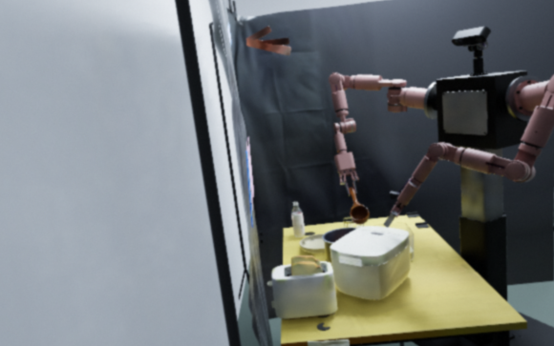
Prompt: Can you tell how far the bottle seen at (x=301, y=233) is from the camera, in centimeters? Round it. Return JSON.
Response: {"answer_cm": 244}

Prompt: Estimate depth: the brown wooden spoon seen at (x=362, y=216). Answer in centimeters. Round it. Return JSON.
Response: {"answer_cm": 208}

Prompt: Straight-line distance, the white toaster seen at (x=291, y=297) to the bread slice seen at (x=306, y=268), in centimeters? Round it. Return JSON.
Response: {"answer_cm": 12}

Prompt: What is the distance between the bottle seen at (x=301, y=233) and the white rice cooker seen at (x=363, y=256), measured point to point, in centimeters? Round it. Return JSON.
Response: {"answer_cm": 82}

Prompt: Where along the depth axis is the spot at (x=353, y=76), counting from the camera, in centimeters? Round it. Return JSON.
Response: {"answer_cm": 228}

